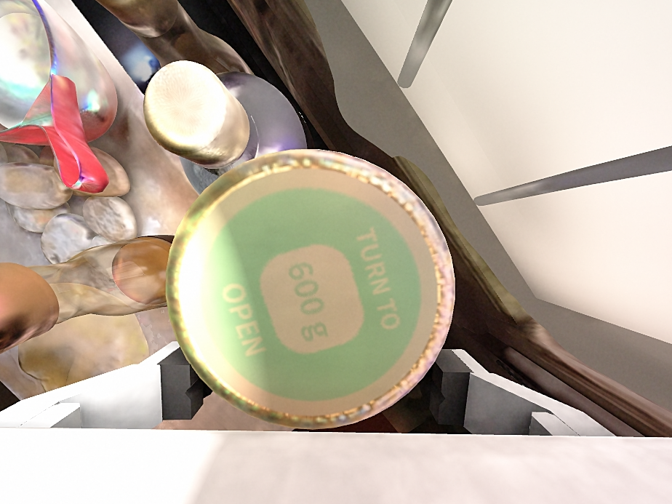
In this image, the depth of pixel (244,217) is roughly 6.5 cm.
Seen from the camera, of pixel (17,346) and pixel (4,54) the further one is pixel (17,346).
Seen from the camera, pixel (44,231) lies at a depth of 32.3 cm.
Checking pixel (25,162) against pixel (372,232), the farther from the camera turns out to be pixel (25,162).
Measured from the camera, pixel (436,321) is 6.8 cm away.
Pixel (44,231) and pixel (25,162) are 9.0 cm apart.
